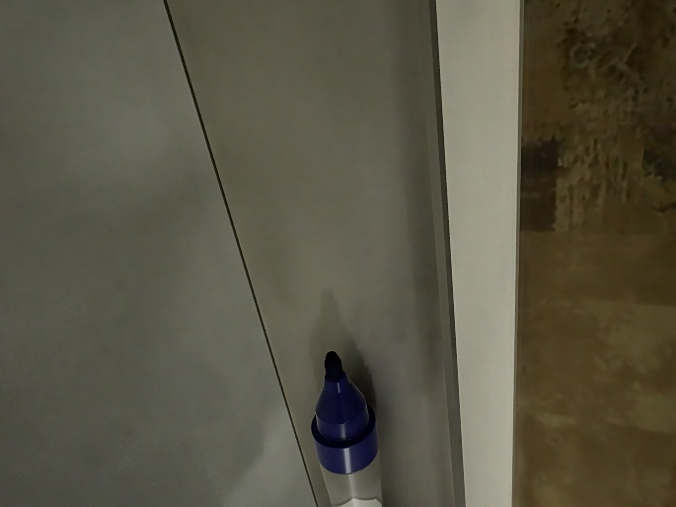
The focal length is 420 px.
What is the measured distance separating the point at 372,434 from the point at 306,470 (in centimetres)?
5.3

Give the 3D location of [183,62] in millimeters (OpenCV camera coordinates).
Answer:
(-32, -41, 97)

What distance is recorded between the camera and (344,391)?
0.103m

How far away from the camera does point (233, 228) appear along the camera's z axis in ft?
0.366

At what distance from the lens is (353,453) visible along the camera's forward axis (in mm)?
104

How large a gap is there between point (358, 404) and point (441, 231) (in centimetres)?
5.3

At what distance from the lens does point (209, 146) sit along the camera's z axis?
10.4 cm

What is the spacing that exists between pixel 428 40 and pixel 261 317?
8.4cm

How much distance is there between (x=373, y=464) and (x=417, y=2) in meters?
0.105

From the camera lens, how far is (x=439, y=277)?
86 mm

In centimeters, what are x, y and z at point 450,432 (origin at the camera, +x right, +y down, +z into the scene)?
(3.0, 4.6, 10.5)

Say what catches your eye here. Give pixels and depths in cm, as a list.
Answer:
- marker (345, 416): 10.2 cm

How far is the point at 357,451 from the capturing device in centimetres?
10.4

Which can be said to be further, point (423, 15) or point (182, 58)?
point (182, 58)

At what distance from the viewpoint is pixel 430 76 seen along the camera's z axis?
0.066 meters

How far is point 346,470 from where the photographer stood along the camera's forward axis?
0.106 m

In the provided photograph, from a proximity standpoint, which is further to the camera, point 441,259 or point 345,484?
point 345,484
